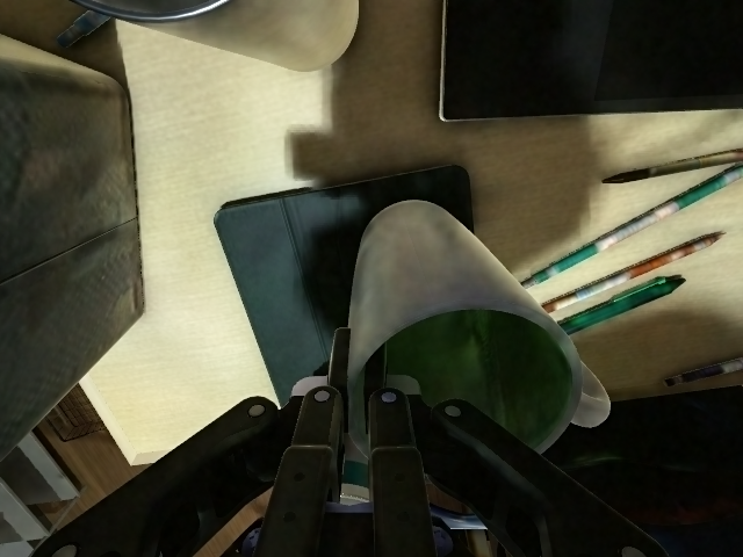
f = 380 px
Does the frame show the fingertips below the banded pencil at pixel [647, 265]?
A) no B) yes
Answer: B
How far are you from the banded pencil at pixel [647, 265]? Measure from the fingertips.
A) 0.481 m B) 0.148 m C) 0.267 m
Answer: C
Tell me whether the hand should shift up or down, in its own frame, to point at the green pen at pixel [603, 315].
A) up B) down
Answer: B
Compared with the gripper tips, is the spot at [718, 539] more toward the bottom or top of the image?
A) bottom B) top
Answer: A
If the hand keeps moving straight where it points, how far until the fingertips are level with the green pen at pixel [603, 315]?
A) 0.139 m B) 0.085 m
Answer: A
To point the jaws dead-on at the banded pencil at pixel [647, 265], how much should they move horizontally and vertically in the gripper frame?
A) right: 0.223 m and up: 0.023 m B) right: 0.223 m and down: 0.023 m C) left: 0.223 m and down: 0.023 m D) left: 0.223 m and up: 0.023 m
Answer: B
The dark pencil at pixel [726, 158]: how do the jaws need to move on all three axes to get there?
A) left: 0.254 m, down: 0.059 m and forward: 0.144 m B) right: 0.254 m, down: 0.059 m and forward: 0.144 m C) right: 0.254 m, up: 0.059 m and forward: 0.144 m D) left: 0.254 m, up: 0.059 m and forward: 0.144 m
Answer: C
